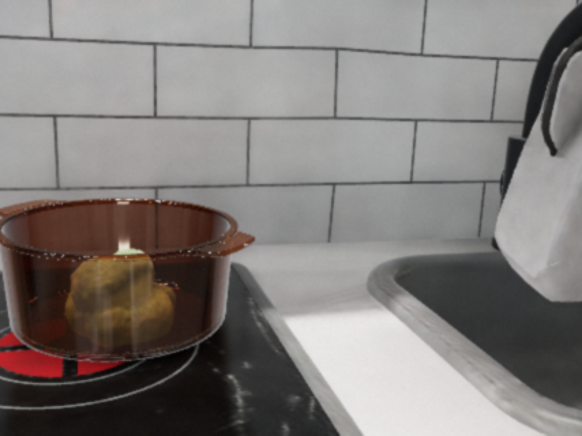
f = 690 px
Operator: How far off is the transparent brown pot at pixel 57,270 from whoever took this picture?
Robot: Roughly 22.1 centimetres.
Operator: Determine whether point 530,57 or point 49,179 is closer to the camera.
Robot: Point 49,179.
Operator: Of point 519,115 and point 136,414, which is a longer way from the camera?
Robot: Point 519,115.
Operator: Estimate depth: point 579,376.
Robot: Roughly 38.4 centimetres.
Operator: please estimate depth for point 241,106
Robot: Roughly 37.4 centimetres.
